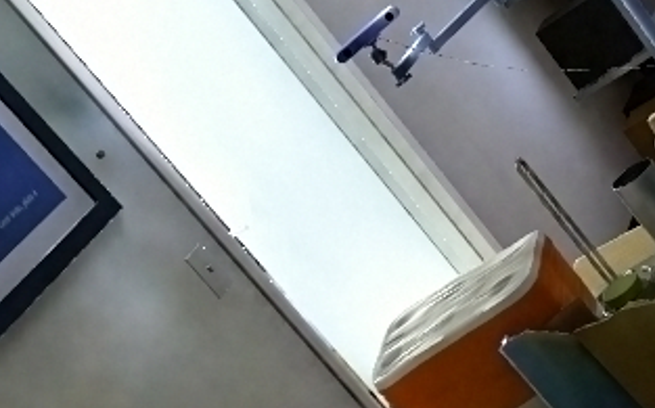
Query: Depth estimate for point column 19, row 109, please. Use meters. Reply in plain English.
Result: 2.92 m.
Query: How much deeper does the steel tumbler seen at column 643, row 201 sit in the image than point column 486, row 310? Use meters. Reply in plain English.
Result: 0.30 m.
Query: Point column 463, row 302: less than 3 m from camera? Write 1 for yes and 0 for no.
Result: 1
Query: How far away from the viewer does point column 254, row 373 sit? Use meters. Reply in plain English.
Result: 3.07 m from the camera.
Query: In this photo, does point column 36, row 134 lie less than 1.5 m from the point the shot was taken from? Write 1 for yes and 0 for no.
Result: 0
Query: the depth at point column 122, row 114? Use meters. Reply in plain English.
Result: 3.15 m, roughly.
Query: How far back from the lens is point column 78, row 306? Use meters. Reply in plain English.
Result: It's about 2.81 m away.
